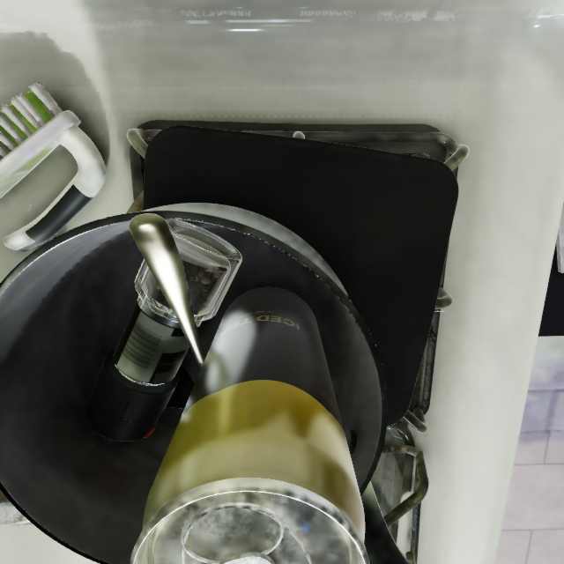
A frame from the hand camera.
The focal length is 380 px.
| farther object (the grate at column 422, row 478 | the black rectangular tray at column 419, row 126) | the grate |
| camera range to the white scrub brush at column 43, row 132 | 22.3 cm |
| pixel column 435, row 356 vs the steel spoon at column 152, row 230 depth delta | 16.7 cm |
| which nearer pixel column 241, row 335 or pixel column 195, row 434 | pixel column 195, row 434 |
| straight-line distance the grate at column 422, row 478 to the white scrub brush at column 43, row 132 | 35.2 cm |
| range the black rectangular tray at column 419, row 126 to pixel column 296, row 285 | 13.5 cm |
